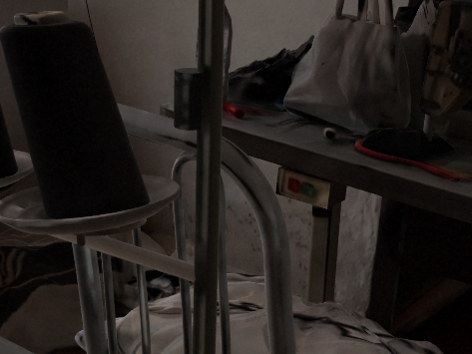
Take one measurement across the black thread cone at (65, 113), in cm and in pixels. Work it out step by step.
Real size ≈ 6.5 cm
Edge pixels: (21, 125), (115, 100)
Size in pixels = √((115 − 21)² + (125 − 100)²) = 97 px
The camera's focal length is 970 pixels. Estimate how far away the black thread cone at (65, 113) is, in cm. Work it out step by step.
Distance from the camera = focal length × real size ÷ size in pixels = 970 × 6.5 ÷ 97 = 65.0 cm
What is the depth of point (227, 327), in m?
1.201
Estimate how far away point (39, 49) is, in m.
0.633
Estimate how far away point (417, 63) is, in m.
1.785
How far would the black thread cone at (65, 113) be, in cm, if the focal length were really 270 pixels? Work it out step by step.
Distance from the camera = focal length × real size ÷ size in pixels = 270 × 6.5 ÷ 97 = 18.1 cm
